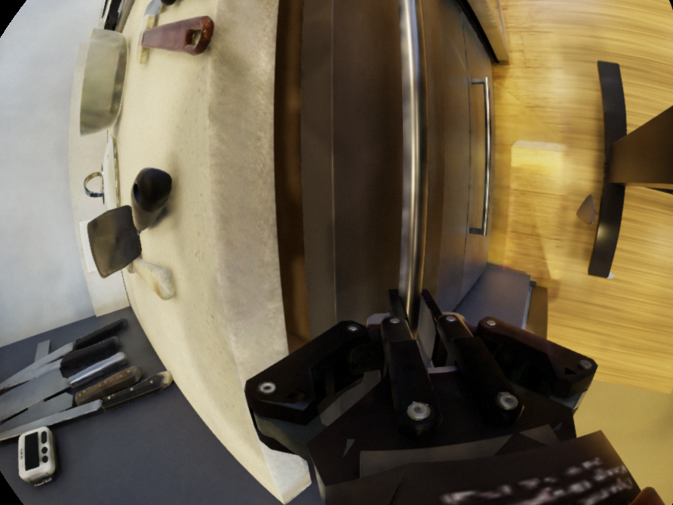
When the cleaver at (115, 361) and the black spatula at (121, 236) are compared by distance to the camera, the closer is the black spatula.
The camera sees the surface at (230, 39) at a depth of 4.1 in.
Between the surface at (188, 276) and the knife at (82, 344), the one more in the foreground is the surface at (188, 276).
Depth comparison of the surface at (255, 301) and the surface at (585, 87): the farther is the surface at (585, 87).
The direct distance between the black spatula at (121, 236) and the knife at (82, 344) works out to 13.4 in.
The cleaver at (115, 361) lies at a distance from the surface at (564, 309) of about 46.4 in.
